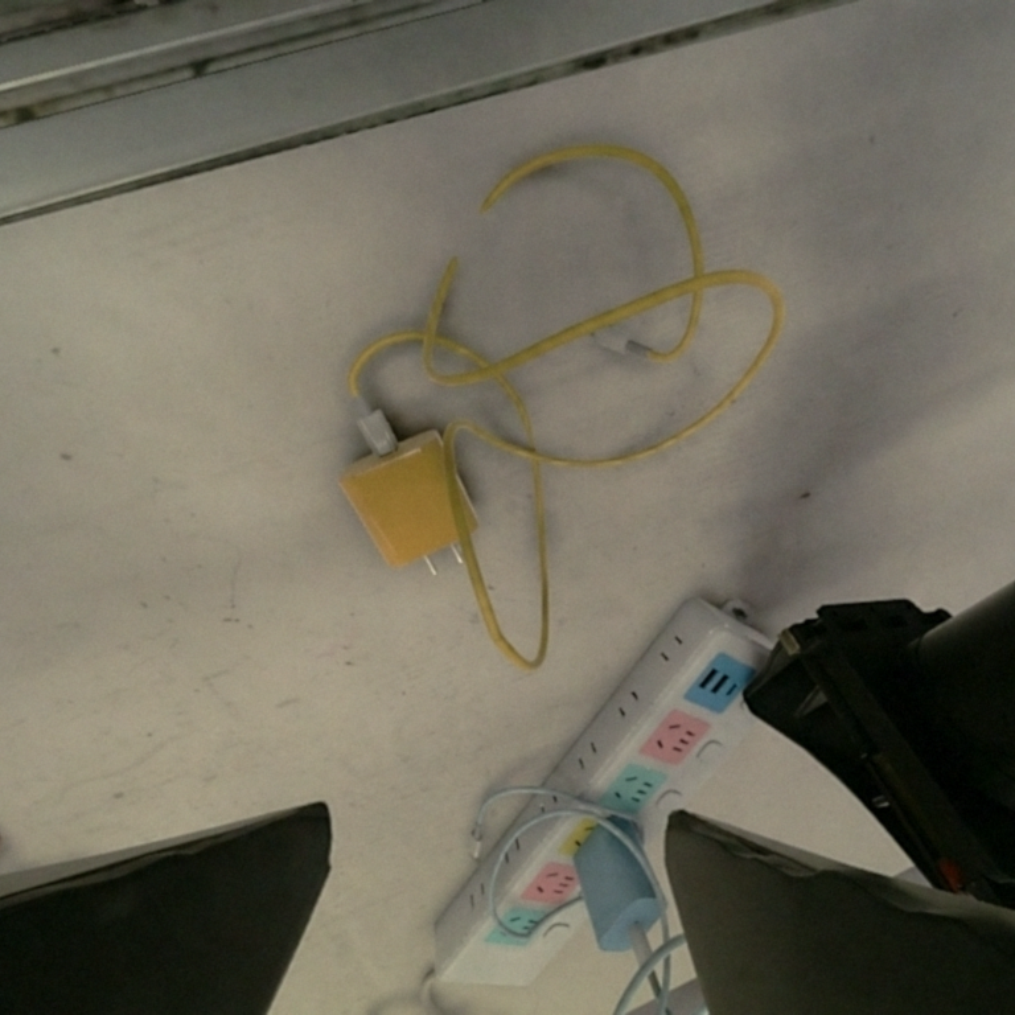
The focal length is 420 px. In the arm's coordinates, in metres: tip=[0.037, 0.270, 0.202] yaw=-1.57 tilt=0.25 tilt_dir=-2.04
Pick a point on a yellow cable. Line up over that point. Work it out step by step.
Yellow cable: at (619, 341)
Going straight down, the gripper lands at: (450, 519)
Gap right in the image ≈ 0.071 m
Gap up in the image ≈ 0.079 m
Image right, in the arm's axes = (cos(yaw), sin(yaw)) = (cos(-1.57), sin(-1.57)) = (0.001, -1.000)
Image up, in the arm's axes = (-sin(yaw), cos(yaw)) = (1.000, 0.001)
Move = gap right × image right + gap up × image up = 0.071 × (0.001, -1.000) + 0.079 × (1.000, 0.001) = (0.079, -0.071) m
Target = tip + move = (0.037, 0.270) + (0.079, -0.071) = (0.116, 0.199) m
Length of the move = √(0.079² + (-0.071)²) = 0.106 m
Lined up already (within 0.02 m)? 0.106 ≥ 0.02, so no
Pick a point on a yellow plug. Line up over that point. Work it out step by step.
Yellow plug: at (406, 518)
Going straight down, the gripper lands at: (450, 519)
Gap right in the image ≈ -0.018 m
Gap up in the image ≈ 0.012 m
Image right, in the arm's axes = (cos(yaw), sin(yaw)) = (cos(-1.57), sin(-1.57)) = (0.001, -1.000)
Image up, in the arm's axes = (-sin(yaw), cos(yaw)) = (1.000, 0.001)
Move = gap right × image right + gap up × image up = -0.018 × (0.001, -1.000) + 0.012 × (1.000, 0.001) = (0.012, 0.018) m
Target = tip + move = (0.037, 0.270) + (0.012, 0.018) = (0.049, 0.288) m
Length of the move = √(0.012² + 0.018²) = 0.022 m
Lined up already (within 0.02 m)? 0.022 ≥ 0.02, so no
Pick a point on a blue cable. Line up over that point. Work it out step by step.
Blue cable: at (660, 954)
Going straight down, the gripper lands at: (450, 519)
Gap right in the image ≈ 0.062 m
Gap up in the image ≈ -0.133 m
Image right, in the arm's axes = (cos(yaw), sin(yaw)) = (cos(-1.57), sin(-1.57)) = (0.001, -1.000)
Image up, in the arm's axes = (-sin(yaw), cos(yaw)) = (1.000, 0.001)
Move = gap right × image right + gap up × image up = 0.062 × (0.001, -1.000) + (-0.133) × (1.000, 0.001) = (-0.133, -0.062) m
Target = tip + move = (0.037, 0.270) + (-0.133, -0.062) = (-0.096, 0.208) m
Length of the move = √((-0.133)² + (-0.062)²) = 0.147 m
Lined up already (within 0.02 m)? 0.147 ≥ 0.02, so no
